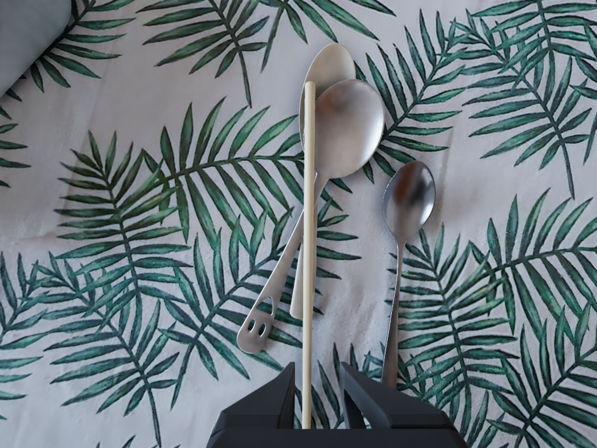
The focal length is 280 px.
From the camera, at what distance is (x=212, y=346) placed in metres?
0.17

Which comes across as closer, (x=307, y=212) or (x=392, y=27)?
(x=307, y=212)

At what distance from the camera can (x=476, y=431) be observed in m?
0.18

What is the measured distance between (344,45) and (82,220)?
0.652 ft

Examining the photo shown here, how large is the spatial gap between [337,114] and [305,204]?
2.23 inches

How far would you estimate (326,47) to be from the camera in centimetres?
15.4

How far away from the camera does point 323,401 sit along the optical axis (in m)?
0.18

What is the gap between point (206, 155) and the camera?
0.18 metres

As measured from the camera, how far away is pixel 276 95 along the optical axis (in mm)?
178

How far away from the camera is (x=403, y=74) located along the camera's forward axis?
0.588 feet

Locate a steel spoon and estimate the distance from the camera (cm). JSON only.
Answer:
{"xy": [417, 195], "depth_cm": 17.1}

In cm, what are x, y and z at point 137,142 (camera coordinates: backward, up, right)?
(-17.7, 5.1, -10.1)

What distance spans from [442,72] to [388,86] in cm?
3.6

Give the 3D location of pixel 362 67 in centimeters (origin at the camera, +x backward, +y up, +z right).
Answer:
(-17.9, 9.9, 4.1)

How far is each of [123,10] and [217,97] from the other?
8.1 centimetres

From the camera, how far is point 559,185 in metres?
0.18
